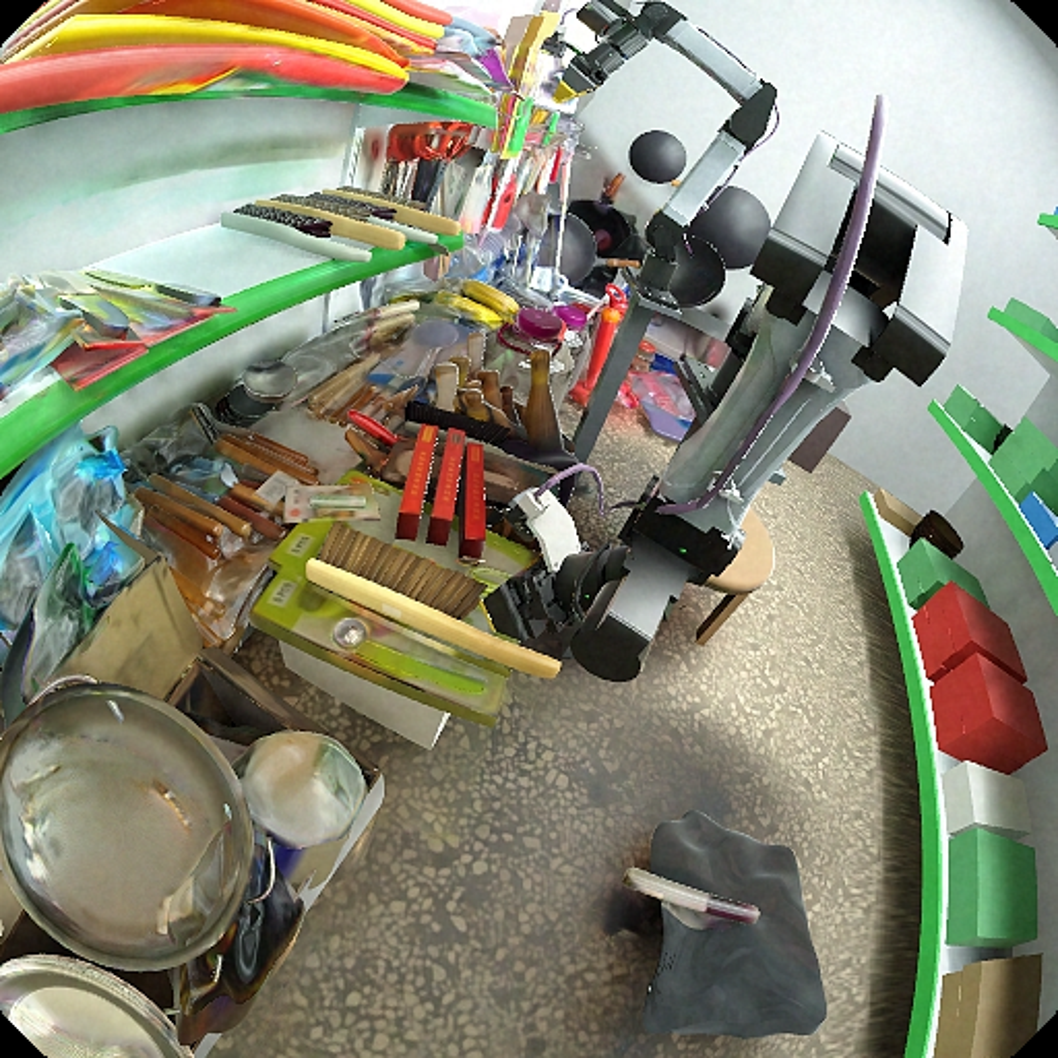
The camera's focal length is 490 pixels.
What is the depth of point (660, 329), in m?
1.678
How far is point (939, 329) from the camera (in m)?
0.141
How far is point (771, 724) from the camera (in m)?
0.880
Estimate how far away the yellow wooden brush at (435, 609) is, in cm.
60.7
